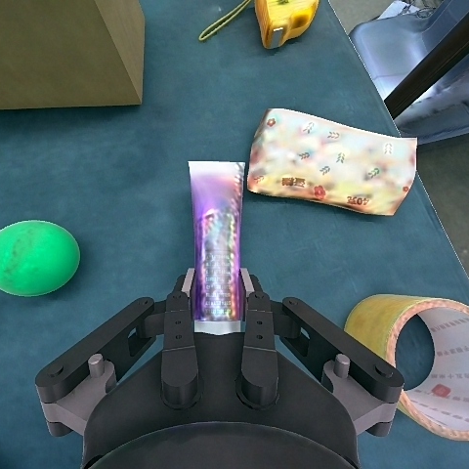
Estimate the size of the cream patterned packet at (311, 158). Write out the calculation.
Physical size ≈ 15.4 cm
Edges: (252, 147), (414, 179)
Apparent size = √((414 - 252)² + (179 - 147)²) = 165 px
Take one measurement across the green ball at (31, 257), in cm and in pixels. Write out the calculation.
Physical size ≈ 5.9 cm
Edges: (31, 220), (31, 296)
Apparent size = 296 - 220 = 76 px
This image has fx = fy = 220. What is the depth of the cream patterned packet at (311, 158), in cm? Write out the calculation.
Distance from the camera = focal length × physical size / apparent size = 220 × 15.4 / 165 = 20.5 cm
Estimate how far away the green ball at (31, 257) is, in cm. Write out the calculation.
Distance from the camera = focal length × physical size / apparent size = 220 × 5.9 / 76 = 17.1 cm
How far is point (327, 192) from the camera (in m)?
0.208
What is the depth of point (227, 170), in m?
0.197
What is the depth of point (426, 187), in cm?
104.3
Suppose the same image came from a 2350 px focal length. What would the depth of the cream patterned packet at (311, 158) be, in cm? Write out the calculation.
Distance from the camera = focal length × physical size / apparent size = 2350 × 15.4 / 165 = 219.3 cm
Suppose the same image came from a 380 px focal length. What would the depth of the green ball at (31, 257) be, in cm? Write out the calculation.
Distance from the camera = focal length × physical size / apparent size = 380 × 5.9 / 76 = 29.5 cm
